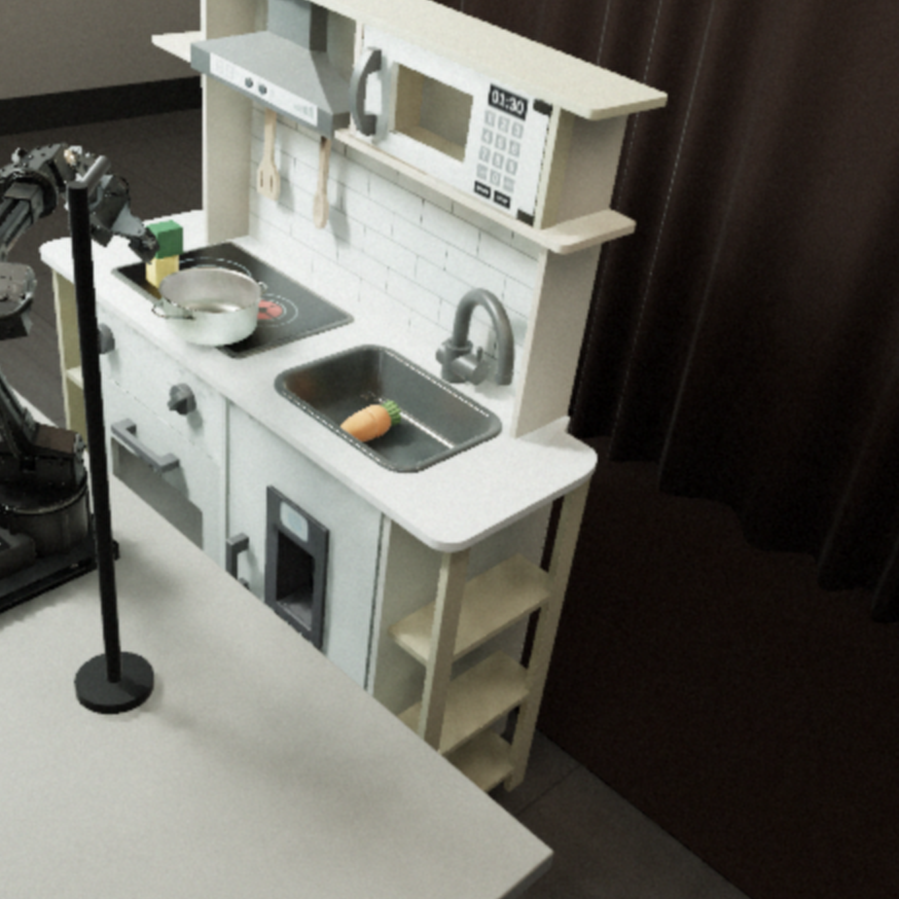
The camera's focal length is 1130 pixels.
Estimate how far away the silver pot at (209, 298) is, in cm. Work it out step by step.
Physical span ~ 12.0 cm
Edges: (159, 291), (256, 318)
Span in the image = sqrt((256 - 159)**2 + (318 - 291)**2) = 101 px
Depth = focal length * physical span / span in the image = 1130 * 12.0 / 101 = 134.3 cm
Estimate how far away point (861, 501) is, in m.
1.950
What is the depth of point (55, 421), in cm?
213.5
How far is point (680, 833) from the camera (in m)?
1.565
